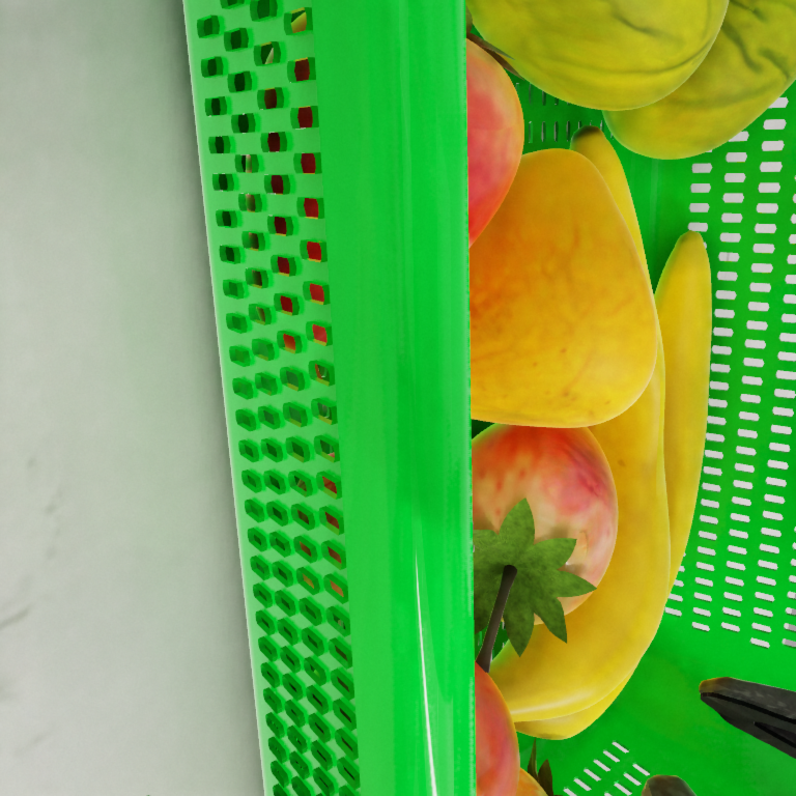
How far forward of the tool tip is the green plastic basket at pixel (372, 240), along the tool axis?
3.5 cm.
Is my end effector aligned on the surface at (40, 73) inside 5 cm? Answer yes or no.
No.
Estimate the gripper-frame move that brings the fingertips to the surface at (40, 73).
Left 6.8 cm, up 6.9 cm and forward 11.5 cm.
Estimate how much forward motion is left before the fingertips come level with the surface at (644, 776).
16.7 cm.
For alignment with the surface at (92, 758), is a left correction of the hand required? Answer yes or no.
Yes.
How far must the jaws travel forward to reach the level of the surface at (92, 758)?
8.0 cm.
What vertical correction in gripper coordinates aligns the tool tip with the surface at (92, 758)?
Down 8.2 cm.
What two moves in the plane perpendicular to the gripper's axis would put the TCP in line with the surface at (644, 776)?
Right 10.3 cm and down 20.2 cm.
